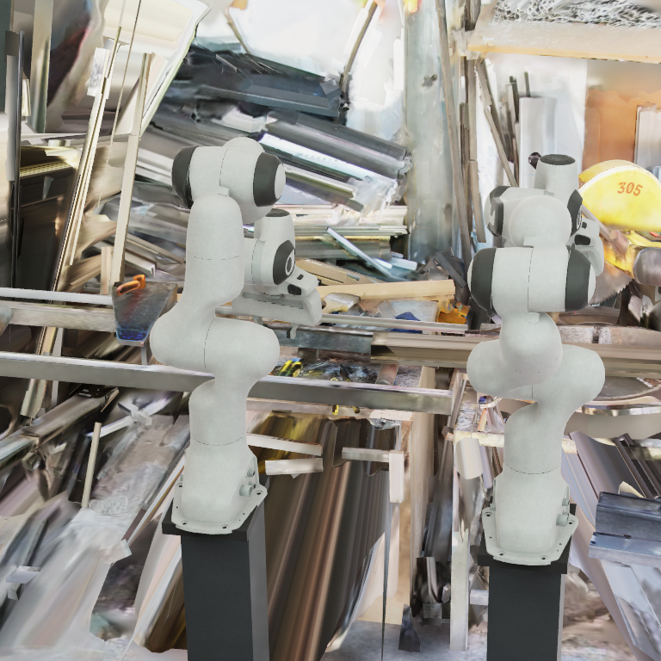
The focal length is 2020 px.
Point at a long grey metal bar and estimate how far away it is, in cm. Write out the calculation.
Position in the image: (331, 392)
Endpoints: (266, 398), (456, 391)
Size in pixels = sqrt((456 - 266)**2 + (398 - 391)**2) = 190 px
True size ~ 40.9 cm
Depth = focal length * true size / size in pixels = 2020 * 40.9 / 190 = 434.8 cm
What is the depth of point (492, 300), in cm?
349.5
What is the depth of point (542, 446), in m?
3.81
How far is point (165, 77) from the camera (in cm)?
486.8
